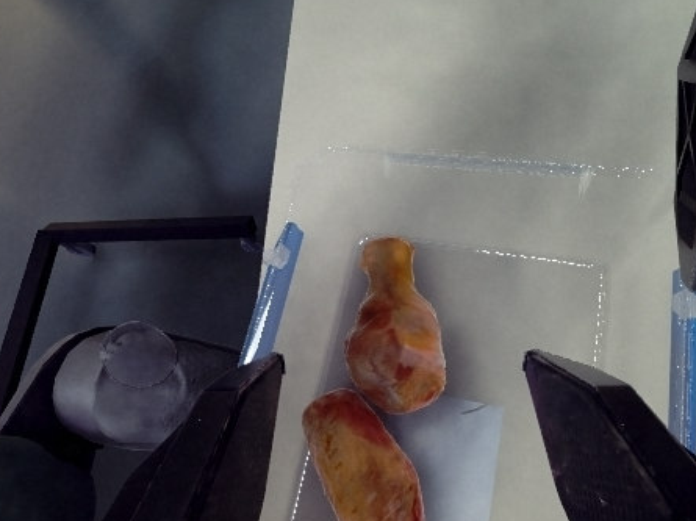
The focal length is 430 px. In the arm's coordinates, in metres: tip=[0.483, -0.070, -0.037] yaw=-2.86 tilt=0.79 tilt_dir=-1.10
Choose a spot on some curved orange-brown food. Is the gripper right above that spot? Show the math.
Curved orange-brown food: at (357, 463)
Spot straight below the gripper: (420, 393)
Offset right in the picture ~ -0.024 m
Offset up in the picture ~ -0.024 m
Picture right, in the arm's axes = (cos(yaw), sin(yaw)) = (cos(-2.86), sin(-2.86)) = (-0.961, -0.278)
Picture up, in the arm's axes = (-sin(yaw), cos(yaw)) = (0.278, -0.961)
Move = offset right * picture right + offset up * picture up = -0.024 * (-0.961, -0.278) + (-0.024) * (0.278, -0.961) = (0.016, 0.030) m
New position = tip + move = (0.483, -0.070) + (0.016, 0.030) = (0.499, -0.040) m
Length of the move = sqrt(0.016**2 + 0.030**2) = 0.034 m
Lined up (within 0.02 m)? 0.034 >= 0.02, so no
